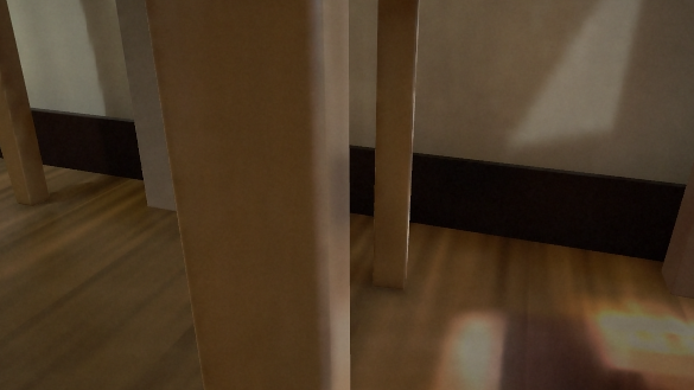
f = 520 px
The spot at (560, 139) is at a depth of 0.614 m.
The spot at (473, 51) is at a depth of 0.608 m.
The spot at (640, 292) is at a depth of 0.558 m.
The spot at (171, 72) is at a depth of 0.102 m.
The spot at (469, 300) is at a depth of 0.543 m.
